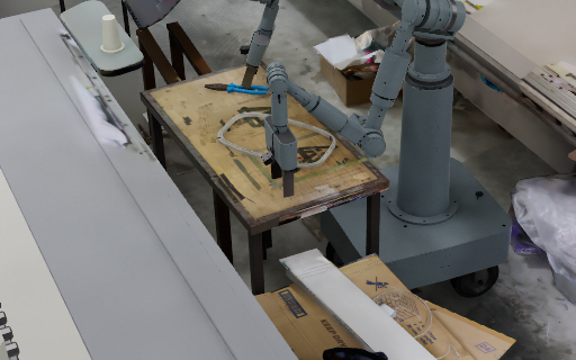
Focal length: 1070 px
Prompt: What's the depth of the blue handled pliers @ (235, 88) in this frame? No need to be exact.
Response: 3.5 m

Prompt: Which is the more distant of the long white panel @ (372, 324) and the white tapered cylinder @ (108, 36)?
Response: The white tapered cylinder

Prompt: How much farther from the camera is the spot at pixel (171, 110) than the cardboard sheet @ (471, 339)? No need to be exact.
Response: 0.5 m

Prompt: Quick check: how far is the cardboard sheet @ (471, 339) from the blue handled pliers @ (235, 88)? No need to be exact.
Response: 1.2 m

